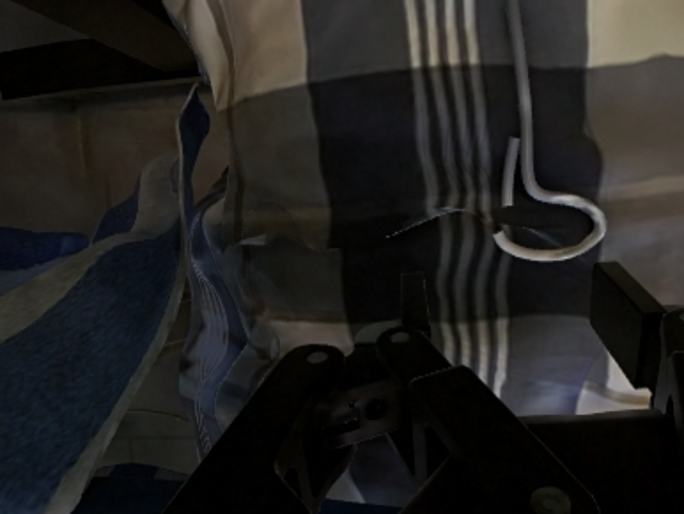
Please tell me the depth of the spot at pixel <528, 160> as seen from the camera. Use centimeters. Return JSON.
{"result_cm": 28.5}

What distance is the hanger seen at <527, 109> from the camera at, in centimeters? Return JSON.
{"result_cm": 28.4}

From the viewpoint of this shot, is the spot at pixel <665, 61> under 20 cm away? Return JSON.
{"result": false}

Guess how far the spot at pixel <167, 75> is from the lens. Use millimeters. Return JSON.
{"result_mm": 899}

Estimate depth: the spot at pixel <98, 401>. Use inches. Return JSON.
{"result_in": 9.7}

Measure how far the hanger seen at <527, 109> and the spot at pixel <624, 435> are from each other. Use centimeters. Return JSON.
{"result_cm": 23.3}

